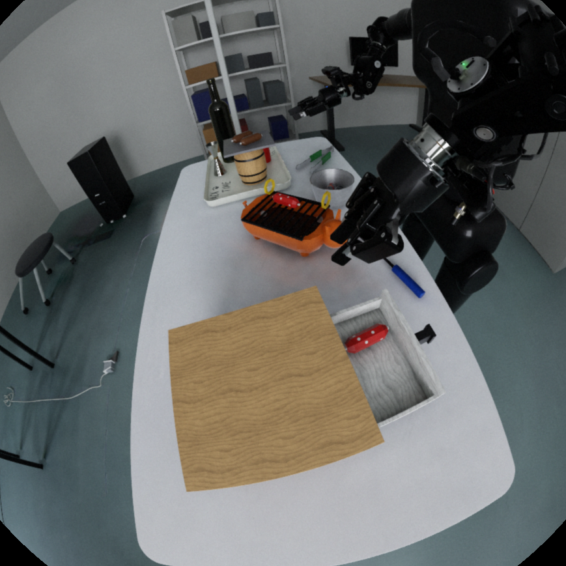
Q: What is the Euclidean distance between the point at x=264, y=180 and the red sausage seen at x=372, y=334?
[A] 19 centimeters
[B] 59 centimeters
[C] 28 centimeters
[D] 41 centimeters
A: [B] 59 centimeters
Q: Say the depth of the slate seen at x=232, y=146.
[A] 65 centimeters
[B] 122 centimeters
A: [A] 65 centimeters
Q: By what amount is the side table seen at x=15, y=341 deeper than the red sausage seen at x=372, y=334?
[A] 29 centimeters
[B] 63 centimeters
[C] 43 centimeters
A: [B] 63 centimeters
Q: What depth would a depth sensor at the camera report for the point at x=415, y=140?
[A] 12 centimeters
[B] 21 centimeters
A: [B] 21 centimeters
Q: Which sits further from the lens, the point at x=215, y=418 or the point at x=241, y=133?
[A] the point at x=215, y=418
[B] the point at x=241, y=133
A: [B] the point at x=241, y=133
Q: camera to the point at x=551, y=217 distance pls
[A] 52 centimeters
[B] 27 centimeters
[C] 101 centimeters
A: [C] 101 centimeters
Q: Report the depth value at the point at x=264, y=180.
[A] 264 centimeters
[B] 74 centimeters
[C] 173 centimeters
[D] 113 centimeters
A: [B] 74 centimeters
